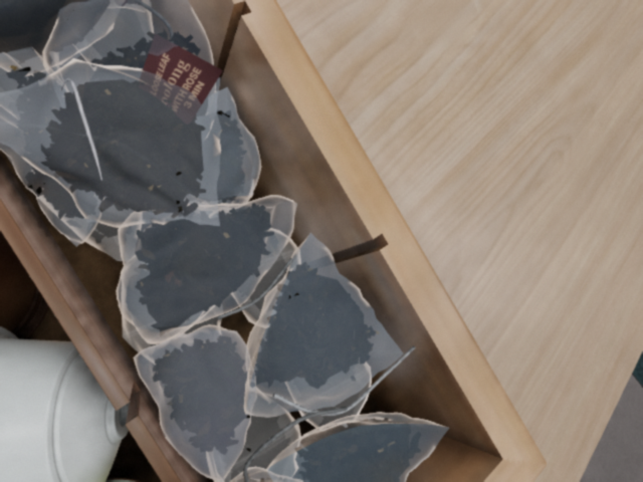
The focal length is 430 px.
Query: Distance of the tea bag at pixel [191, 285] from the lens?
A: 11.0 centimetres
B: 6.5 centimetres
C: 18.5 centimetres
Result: A
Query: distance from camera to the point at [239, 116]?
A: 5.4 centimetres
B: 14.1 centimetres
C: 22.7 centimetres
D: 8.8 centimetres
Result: B
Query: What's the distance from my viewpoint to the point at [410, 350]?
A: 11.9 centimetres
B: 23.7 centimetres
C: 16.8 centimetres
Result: A
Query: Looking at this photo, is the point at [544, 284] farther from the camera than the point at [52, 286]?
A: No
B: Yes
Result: B
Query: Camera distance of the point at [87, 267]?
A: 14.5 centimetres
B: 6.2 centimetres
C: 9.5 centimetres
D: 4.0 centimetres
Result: A
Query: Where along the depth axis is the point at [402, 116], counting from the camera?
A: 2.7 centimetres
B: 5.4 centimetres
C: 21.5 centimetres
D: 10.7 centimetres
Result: C
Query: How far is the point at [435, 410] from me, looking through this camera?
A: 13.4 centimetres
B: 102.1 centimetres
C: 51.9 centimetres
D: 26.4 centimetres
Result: A
